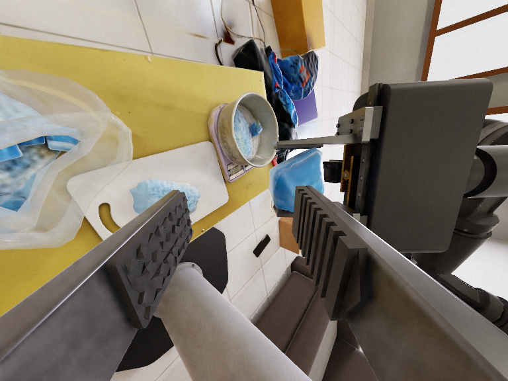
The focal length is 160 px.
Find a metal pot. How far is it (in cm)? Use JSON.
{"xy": [248, 100], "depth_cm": 44.6}
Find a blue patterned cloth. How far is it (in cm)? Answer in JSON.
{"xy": [294, 83], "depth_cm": 88.4}
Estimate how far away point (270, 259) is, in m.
1.22
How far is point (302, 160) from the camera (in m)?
0.12
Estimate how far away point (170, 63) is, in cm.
35.5
